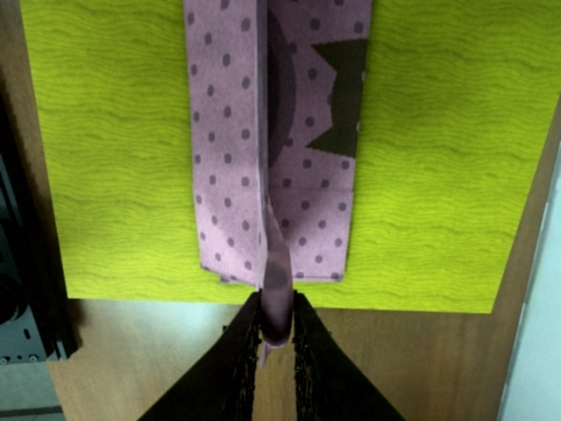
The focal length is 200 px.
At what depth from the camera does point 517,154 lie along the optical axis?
0.197m

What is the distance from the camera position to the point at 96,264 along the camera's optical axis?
20.6cm

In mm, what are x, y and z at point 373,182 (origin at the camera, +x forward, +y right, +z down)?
(198, 93, -28)

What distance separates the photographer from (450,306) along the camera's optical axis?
9.07 inches

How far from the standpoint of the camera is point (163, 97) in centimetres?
17.7

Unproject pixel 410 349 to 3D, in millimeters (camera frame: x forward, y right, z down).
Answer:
(341, 223, 239)

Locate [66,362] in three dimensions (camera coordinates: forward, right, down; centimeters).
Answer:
(32.3, -34.9, 24.8)

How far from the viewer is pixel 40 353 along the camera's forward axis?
10.57 inches

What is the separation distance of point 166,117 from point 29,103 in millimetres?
224

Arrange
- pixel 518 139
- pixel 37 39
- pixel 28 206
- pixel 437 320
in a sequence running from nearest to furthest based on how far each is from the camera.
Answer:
1. pixel 37 39
2. pixel 518 139
3. pixel 28 206
4. pixel 437 320

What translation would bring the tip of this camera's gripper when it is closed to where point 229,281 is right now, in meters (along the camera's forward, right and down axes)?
(0.114, -0.052, 0.034)

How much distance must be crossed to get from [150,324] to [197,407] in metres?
0.368

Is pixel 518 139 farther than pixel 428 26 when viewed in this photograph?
Yes

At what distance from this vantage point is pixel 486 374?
35.7cm

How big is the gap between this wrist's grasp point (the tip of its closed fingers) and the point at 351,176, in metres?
0.138

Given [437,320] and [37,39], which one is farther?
[437,320]

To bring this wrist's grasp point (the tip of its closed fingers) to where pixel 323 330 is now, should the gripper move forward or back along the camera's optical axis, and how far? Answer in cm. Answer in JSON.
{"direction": "back", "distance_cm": 3.3}

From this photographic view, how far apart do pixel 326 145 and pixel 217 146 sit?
0.096 m

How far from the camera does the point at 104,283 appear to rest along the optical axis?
0.690ft

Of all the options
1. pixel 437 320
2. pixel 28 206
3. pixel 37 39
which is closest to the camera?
pixel 37 39

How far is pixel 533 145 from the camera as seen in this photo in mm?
196

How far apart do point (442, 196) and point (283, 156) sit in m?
0.169

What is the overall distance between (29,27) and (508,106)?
0.426 meters

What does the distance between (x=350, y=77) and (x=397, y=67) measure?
4.8 cm

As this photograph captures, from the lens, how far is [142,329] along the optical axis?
31.5 centimetres

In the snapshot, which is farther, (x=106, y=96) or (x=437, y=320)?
(x=437, y=320)

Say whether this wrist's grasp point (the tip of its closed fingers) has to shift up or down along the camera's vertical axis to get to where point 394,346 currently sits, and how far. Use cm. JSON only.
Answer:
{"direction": "down", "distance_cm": 19.2}
